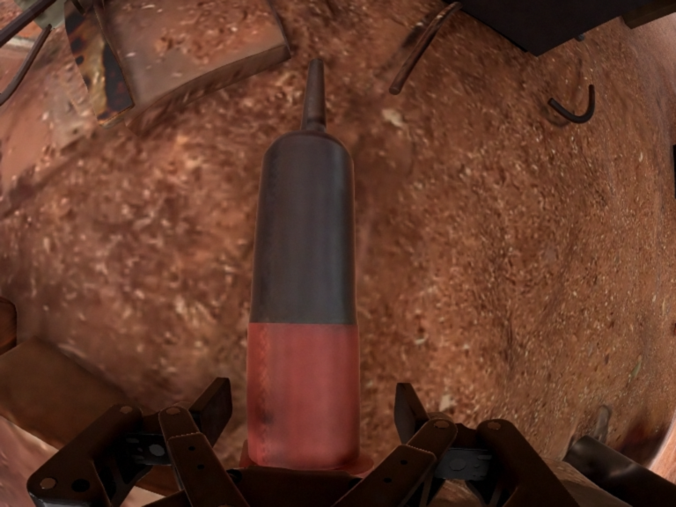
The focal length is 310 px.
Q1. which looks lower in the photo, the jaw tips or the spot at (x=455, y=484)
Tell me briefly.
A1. The spot at (x=455, y=484) is lower in the photo.

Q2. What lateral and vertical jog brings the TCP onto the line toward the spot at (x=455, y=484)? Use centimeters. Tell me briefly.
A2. 9.8 centimetres to the right and 9.7 centimetres down, then it's aligned.

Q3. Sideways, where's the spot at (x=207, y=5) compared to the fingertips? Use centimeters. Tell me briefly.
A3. Just about 7.4 centimetres to the left.

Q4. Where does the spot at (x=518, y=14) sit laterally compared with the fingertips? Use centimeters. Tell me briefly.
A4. Something like 17.8 centimetres to the right.

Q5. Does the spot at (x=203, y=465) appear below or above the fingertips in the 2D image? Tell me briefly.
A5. In the 2D image, the spot at (x=203, y=465) is below the fingertips.

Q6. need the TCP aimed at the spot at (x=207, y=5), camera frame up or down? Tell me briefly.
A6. Up, in its own frame.

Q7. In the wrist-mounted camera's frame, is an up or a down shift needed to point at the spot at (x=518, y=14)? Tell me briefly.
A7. Up, toward the spot at (x=518, y=14).

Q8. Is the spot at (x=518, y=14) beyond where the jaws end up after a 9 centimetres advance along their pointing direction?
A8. Nope.

